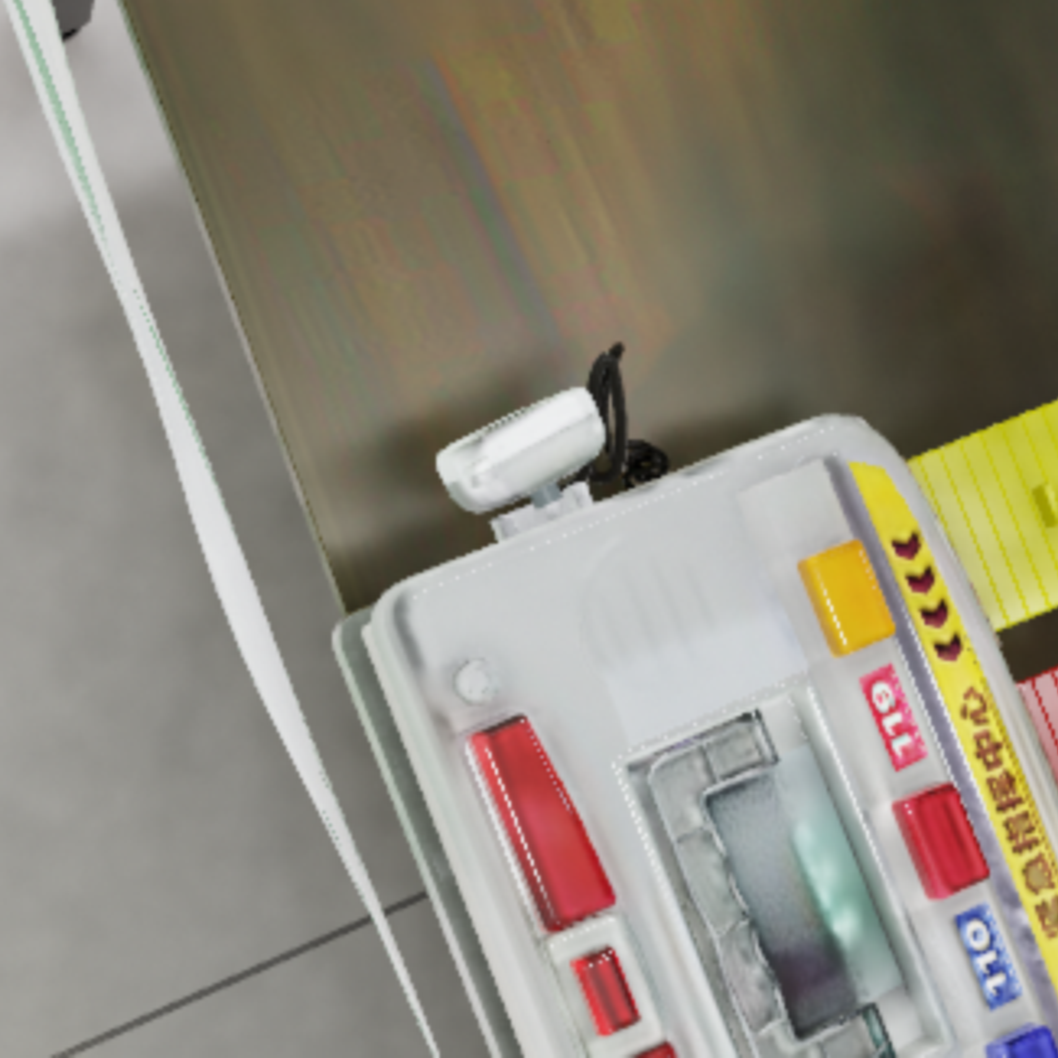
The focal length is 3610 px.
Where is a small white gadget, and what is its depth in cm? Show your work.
Position in the image: (545, 431)
Edges: (453, 497), (601, 423)
Apparent span = √((601 - 453)² + (497 - 423)²) = 165 px
Actual span ≈ 4.7 cm
Distance from the camera = focal length · actual span / apparent span = 3610 · 4.7 / 165 = 102.8 cm
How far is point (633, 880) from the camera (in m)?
0.956
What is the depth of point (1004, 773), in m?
1.007
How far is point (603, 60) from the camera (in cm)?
114.9
